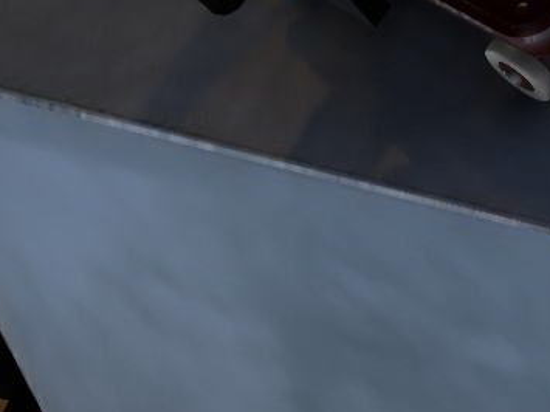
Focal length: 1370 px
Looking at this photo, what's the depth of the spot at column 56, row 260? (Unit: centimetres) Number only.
44.8
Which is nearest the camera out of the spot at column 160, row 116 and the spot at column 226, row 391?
spot at column 160, row 116
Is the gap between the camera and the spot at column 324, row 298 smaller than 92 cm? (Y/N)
Y
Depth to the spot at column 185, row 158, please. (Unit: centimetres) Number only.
37.2
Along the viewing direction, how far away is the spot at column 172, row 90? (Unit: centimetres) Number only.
37.5
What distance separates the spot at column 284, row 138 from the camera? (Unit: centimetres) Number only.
35.9
